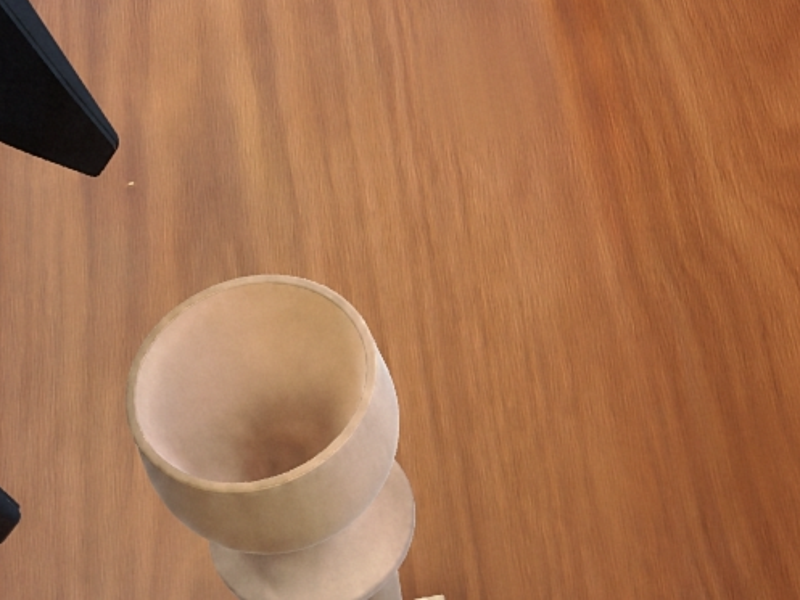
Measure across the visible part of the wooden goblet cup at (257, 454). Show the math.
Physical size ~ 4.6 cm
Endpoints: (158, 493), (397, 400)
Size in the image = sqrt((397 - 158)**2 + (493 - 400)**2) = 256 px
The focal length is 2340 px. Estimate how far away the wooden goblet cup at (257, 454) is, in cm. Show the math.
Depth = focal length * physical size / size in the image = 2340 * 4.6 / 256 = 42.0 cm
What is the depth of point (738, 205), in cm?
66.9
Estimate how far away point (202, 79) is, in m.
0.718
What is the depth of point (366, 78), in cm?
71.1
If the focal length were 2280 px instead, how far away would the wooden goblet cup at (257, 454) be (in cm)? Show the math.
Depth = focal length * physical size / size in the image = 2280 * 4.6 / 256 = 41.0 cm
